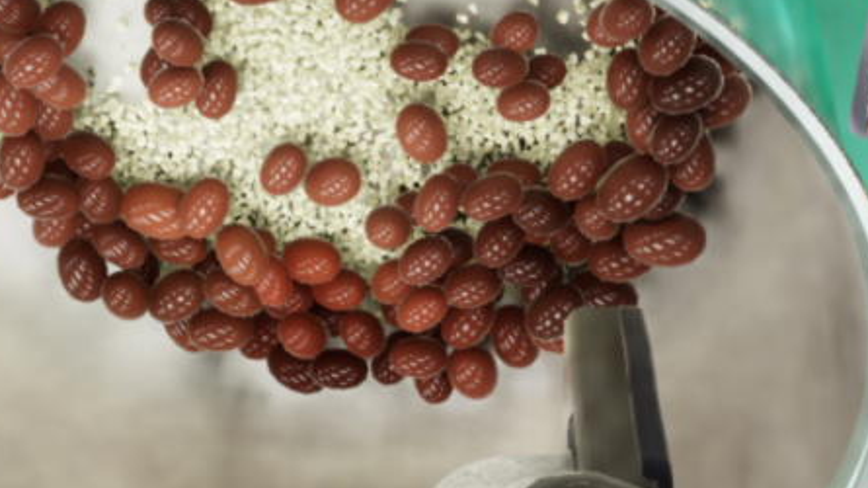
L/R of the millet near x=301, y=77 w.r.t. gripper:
Left
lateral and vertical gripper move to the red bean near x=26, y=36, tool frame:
8.6 cm to the left and 2.8 cm up
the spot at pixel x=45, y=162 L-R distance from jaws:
8.8 cm to the left
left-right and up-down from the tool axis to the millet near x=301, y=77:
5.5 cm to the left and 2.1 cm up
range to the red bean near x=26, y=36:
20.0 cm
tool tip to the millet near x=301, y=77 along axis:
4.5 cm
